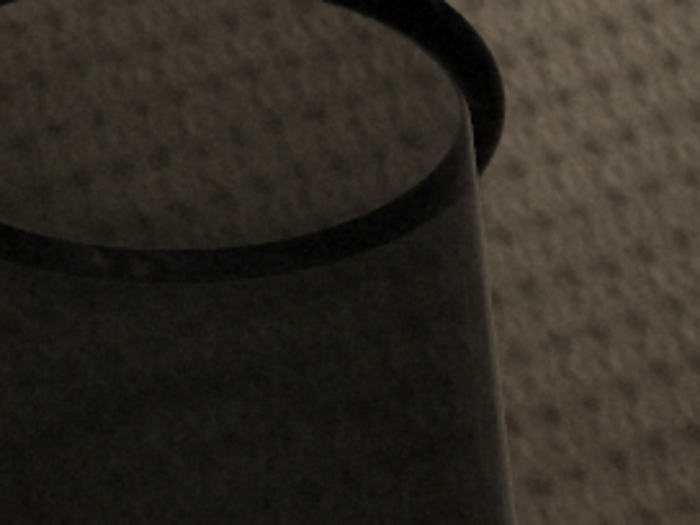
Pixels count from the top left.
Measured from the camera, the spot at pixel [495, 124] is 158 mm away.
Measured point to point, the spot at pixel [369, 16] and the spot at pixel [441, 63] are 14 mm apart.
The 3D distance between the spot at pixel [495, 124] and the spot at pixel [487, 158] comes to 9 mm.
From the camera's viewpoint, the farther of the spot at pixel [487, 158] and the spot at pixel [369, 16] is the spot at pixel [487, 158].
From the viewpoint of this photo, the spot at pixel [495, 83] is 150 mm away.
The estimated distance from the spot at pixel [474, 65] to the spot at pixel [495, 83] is 7 mm.
